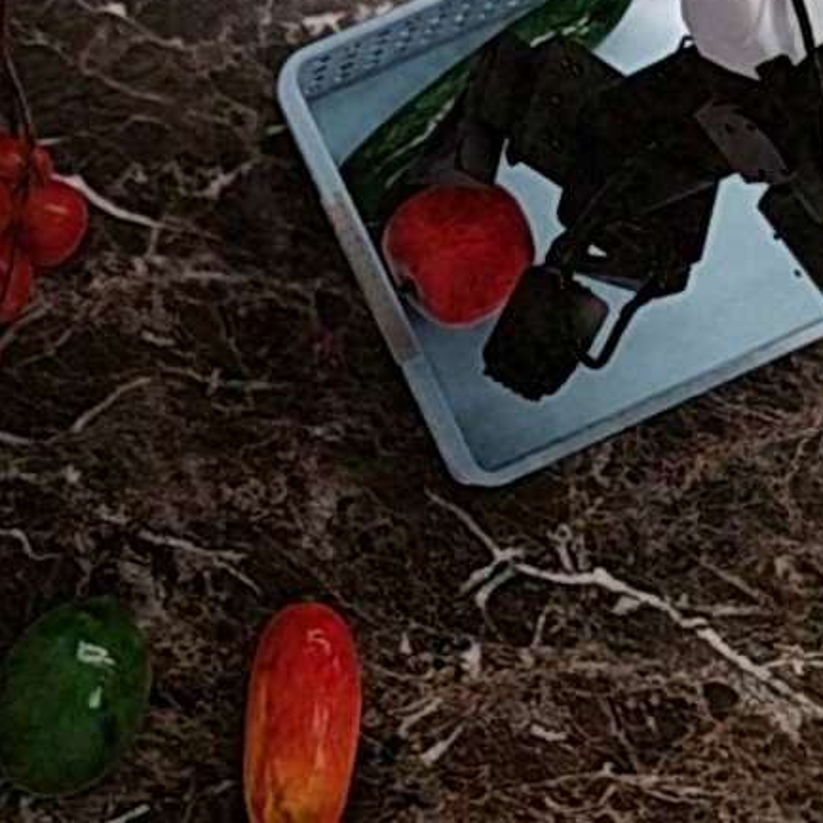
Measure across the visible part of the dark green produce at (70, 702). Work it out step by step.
Actual span ~ 7.1 cm
Endpoints: (31, 623), (106, 772)
Span in pixels = sqrt((106 - 31)**2 + (772 - 623)**2) = 167 px
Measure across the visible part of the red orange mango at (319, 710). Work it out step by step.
Actual span ~ 5.0 cm
Endpoints: (247, 707), (360, 712)
Span in pixels = sqrt((360 - 247)**2 + (712 - 707)**2) = 113 px
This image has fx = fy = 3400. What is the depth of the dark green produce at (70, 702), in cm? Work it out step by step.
Distance = focal length * actual span / span in pixels = 3400 * 7.1 / 167 = 144.6 cm
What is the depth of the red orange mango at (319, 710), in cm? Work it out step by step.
Distance = focal length * actual span / span in pixels = 3400 * 5.0 / 113 = 150.4 cm
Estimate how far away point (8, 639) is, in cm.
150.8
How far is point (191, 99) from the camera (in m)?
1.574
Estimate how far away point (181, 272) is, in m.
1.555
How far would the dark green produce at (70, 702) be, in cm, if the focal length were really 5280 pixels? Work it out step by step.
Distance = focal length * actual span / span in pixels = 5280 * 7.1 / 167 = 224.5 cm
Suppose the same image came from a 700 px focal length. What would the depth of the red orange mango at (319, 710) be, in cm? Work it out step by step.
Distance = focal length * actual span / span in pixels = 700 * 5.0 / 113 = 31.0 cm
